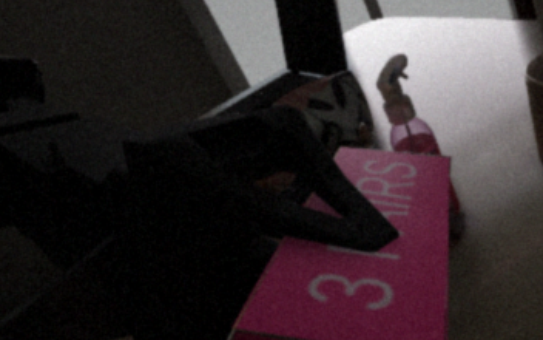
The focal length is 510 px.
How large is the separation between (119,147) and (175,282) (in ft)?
0.290

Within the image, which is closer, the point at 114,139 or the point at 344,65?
the point at 114,139

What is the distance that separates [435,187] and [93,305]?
13.7 cm

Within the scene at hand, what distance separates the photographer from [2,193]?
11.22 inches

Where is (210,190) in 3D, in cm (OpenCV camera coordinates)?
(-1.8, 0.6, 15.4)

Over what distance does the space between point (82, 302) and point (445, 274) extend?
5.39 inches

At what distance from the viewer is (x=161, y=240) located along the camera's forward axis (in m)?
0.181

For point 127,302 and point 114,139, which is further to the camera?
point 114,139

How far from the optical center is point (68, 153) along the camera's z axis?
24.6 cm

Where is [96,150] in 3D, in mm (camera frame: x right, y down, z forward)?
(-81, -9, 248)

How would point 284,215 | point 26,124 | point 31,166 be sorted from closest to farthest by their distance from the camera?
point 284,215
point 31,166
point 26,124

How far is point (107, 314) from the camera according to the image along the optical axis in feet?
0.678

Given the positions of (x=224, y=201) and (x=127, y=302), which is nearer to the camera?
(x=224, y=201)

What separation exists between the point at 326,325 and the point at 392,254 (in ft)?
0.115

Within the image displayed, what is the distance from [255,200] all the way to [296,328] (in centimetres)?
4.9

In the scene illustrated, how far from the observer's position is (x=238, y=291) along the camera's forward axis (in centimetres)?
24.8

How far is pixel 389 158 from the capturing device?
20.4cm

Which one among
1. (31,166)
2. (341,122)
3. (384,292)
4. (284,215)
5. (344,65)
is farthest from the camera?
(344,65)

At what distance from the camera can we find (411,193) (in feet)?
0.569

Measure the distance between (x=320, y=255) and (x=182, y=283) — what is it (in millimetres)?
74

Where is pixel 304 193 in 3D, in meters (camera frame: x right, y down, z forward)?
(0.040, 0.028, 0.580)

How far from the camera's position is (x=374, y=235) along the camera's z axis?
0.143 m

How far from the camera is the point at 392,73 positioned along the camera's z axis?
1.478 ft
